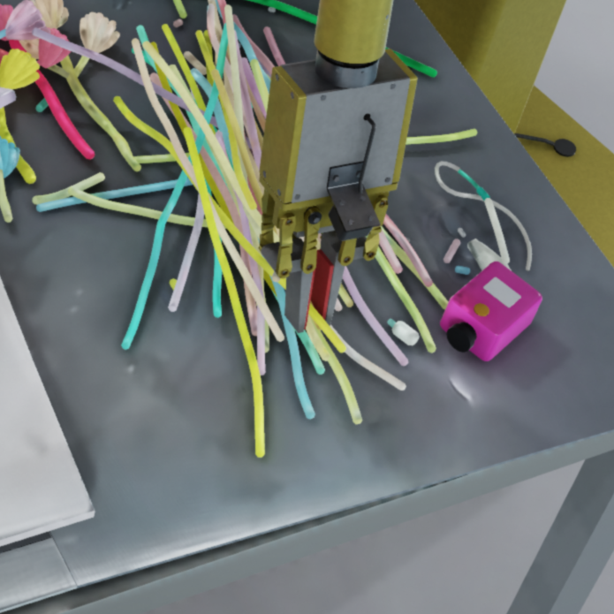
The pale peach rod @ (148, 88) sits 160cm from the camera.
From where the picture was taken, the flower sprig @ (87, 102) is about 164cm away.
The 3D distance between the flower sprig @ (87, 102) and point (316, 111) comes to 33cm.
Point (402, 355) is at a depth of 153cm.
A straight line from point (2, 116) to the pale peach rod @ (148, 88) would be 12cm long.
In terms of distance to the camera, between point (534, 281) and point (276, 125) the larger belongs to point (534, 281).
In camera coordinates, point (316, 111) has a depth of 136cm.
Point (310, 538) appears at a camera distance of 144cm.
